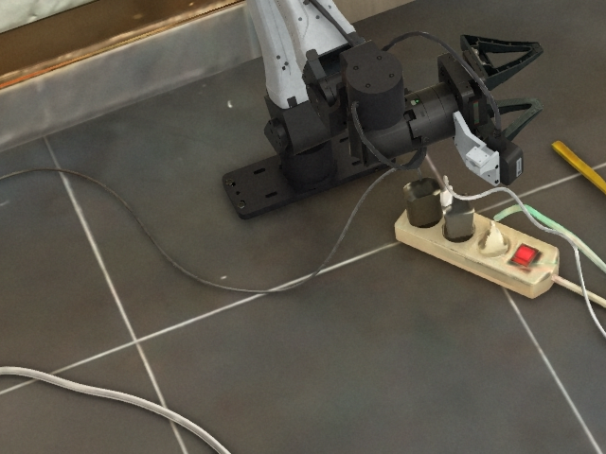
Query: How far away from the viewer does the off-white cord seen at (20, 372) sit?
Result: 2.59 m
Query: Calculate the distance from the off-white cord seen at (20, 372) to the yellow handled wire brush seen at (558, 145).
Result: 0.68 m
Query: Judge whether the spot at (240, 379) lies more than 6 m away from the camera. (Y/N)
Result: N
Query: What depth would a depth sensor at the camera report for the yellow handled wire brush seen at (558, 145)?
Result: 2.71 m
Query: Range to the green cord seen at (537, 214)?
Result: 2.54 m
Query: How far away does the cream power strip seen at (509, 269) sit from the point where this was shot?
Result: 2.58 m
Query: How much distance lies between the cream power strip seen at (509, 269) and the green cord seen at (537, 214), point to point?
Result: 0.08 m
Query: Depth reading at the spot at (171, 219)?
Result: 2.71 m
